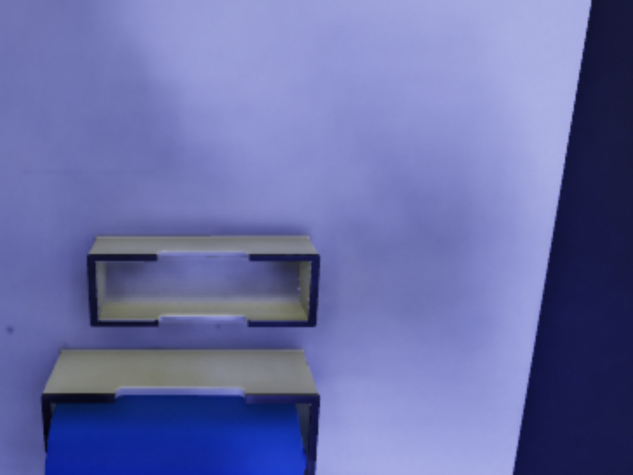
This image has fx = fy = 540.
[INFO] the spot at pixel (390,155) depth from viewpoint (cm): 14.1
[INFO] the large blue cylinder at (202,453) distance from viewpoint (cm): 12.3
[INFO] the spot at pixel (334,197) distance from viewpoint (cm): 14.2
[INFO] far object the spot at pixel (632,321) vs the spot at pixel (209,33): spot at pixel (632,321)
